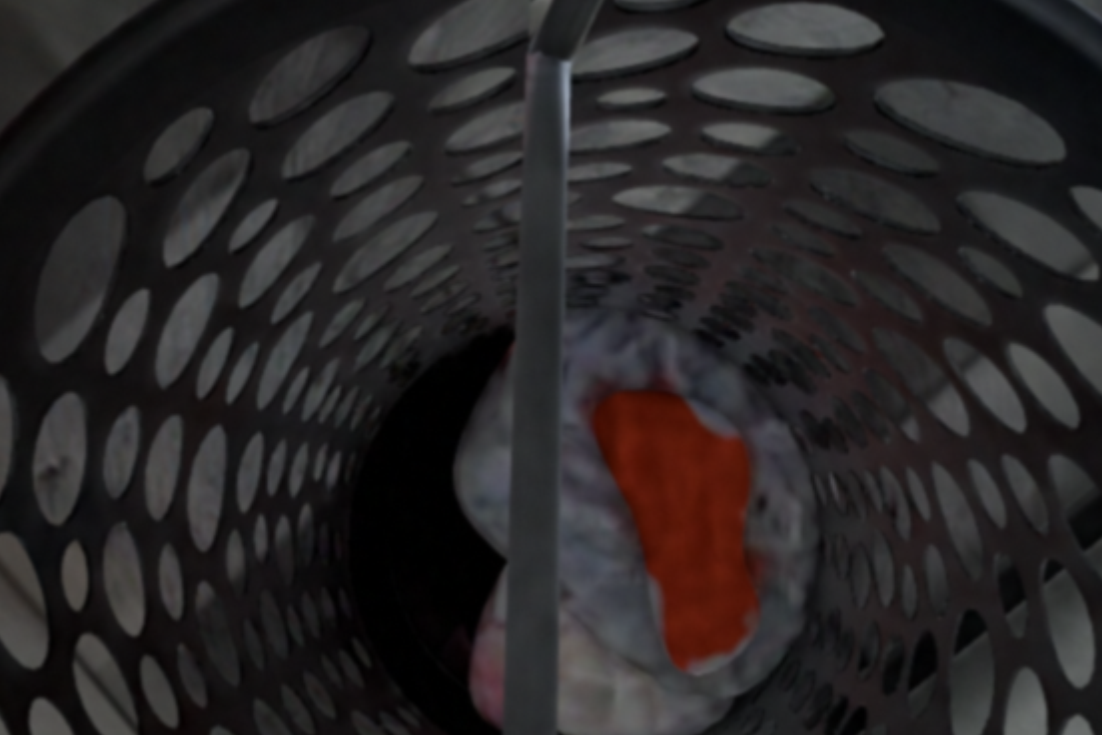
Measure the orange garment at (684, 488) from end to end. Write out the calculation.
Physical span ≈ 16.4 cm
Edge pixels: (653, 389), (738, 654)
Apparent span = √((738 − 653)² + (654 − 389)²) = 278 px
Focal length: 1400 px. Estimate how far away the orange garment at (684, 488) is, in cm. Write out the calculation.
Distance from the camera = focal length × physical span ÷ apparent span = 1400 × 16.4 ÷ 278 = 82.6 cm
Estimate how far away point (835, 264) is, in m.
0.602
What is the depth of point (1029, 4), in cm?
35.6
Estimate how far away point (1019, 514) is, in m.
0.574
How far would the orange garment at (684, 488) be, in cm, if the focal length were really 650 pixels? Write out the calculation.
Distance from the camera = focal length × physical span ÷ apparent span = 650 × 16.4 ÷ 278 = 38.3 cm
